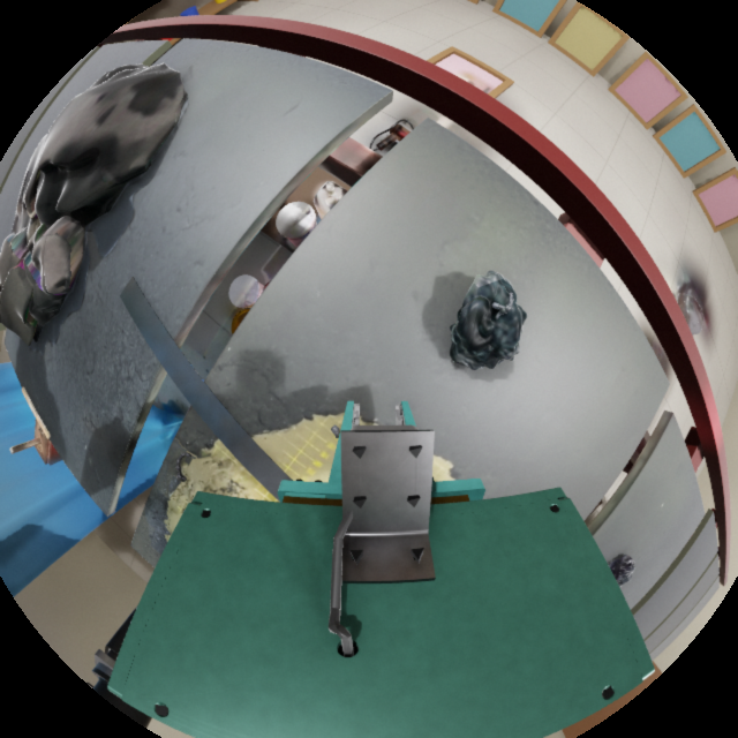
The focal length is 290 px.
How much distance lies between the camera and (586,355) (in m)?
0.215

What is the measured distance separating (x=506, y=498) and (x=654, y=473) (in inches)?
14.34

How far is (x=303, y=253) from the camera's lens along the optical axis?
208 mm

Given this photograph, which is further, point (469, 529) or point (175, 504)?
point (175, 504)

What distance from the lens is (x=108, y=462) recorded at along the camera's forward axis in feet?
0.759

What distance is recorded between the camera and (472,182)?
0.656 feet

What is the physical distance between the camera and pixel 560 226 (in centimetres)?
20.2

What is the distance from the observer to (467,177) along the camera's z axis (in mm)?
199

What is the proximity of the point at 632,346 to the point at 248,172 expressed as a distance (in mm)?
406

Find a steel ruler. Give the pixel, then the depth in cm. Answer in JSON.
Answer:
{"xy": [260, 464], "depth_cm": 22.5}

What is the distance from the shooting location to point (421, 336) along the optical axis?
0.215m

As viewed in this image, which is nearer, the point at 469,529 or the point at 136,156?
the point at 469,529

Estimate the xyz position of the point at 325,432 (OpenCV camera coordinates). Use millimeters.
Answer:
(-34, 50, 223)

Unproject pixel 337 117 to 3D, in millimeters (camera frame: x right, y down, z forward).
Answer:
(-29, -228, 193)

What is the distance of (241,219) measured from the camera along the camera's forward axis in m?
0.205

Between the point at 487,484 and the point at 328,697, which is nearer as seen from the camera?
the point at 328,697

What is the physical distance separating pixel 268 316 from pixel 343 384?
79 millimetres

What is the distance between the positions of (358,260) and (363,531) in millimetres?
184
